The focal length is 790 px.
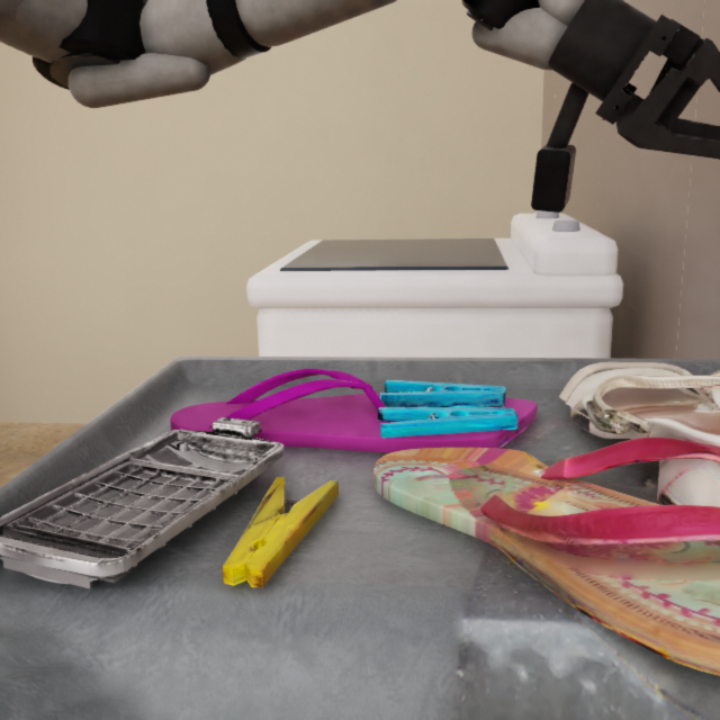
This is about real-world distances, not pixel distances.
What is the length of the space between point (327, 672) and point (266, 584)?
4.7 centimetres

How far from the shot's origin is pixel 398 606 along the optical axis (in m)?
0.320

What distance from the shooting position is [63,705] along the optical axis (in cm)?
29.8

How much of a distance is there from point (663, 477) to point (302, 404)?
0.246 metres

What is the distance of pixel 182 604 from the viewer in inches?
12.91

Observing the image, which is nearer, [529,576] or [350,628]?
[350,628]

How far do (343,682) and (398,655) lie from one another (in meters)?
0.024

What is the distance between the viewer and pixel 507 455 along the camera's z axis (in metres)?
0.448

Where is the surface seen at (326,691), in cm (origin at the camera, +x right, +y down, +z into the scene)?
(-1.3, 12.9, 30.6)

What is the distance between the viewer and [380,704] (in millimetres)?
303

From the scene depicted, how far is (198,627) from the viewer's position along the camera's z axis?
12.62 inches

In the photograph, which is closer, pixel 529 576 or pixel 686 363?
pixel 529 576

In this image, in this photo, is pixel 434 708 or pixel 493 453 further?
pixel 493 453

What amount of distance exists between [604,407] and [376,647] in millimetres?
214

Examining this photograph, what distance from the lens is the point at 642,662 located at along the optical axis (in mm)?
298

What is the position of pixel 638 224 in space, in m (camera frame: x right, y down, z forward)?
(0.530, -0.258, 1.503)

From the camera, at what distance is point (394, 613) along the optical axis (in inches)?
12.51
